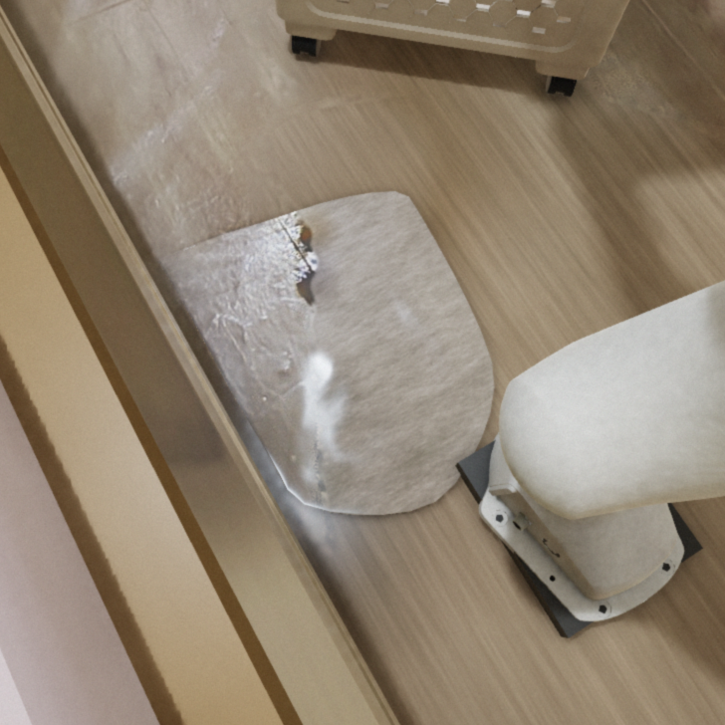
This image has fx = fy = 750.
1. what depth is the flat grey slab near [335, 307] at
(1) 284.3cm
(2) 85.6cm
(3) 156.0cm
2
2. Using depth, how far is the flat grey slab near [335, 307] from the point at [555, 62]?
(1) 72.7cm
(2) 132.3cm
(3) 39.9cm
3
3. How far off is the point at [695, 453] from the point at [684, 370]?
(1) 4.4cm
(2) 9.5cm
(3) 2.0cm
1
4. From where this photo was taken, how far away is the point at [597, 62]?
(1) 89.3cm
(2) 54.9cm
1
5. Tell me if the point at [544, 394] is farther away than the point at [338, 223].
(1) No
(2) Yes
1
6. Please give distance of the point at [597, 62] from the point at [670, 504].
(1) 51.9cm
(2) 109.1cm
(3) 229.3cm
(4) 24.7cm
1
